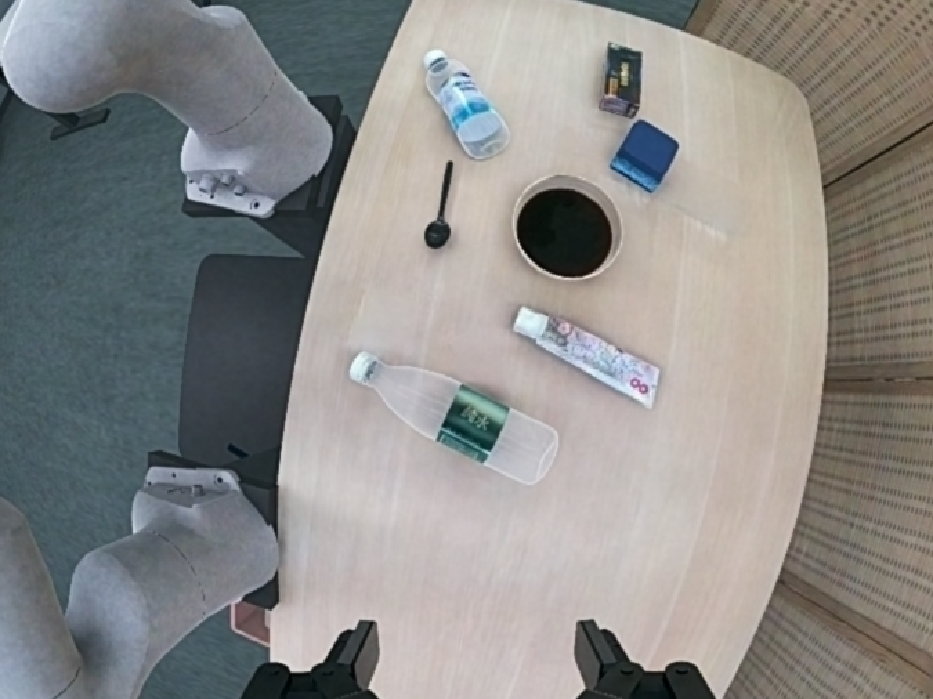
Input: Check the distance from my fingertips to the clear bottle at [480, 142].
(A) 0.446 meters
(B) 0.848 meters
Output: A
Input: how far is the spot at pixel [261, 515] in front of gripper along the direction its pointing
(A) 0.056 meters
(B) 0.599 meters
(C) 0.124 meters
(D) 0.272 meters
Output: D
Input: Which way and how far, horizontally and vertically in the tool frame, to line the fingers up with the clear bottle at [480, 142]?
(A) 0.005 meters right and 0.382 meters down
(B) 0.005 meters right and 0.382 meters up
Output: B
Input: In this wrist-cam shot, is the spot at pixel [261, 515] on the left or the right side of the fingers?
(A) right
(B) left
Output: B
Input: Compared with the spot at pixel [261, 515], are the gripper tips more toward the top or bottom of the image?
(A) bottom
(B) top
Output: A
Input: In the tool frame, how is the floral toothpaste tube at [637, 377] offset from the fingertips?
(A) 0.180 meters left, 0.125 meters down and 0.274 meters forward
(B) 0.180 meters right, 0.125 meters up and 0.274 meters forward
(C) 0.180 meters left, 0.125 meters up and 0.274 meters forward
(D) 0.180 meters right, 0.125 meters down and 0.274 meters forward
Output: B
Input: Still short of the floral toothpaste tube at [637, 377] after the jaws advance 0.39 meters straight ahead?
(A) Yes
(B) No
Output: B
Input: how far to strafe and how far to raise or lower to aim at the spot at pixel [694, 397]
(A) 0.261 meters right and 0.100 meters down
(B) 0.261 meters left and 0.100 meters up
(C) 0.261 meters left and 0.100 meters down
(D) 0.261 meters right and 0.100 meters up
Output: D
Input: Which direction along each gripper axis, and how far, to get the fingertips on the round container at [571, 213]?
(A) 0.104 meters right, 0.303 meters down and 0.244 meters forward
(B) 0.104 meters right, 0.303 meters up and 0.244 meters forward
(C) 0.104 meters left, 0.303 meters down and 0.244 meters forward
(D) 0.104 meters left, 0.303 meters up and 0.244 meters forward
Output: B
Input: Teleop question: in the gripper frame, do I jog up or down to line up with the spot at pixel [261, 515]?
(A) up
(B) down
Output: B
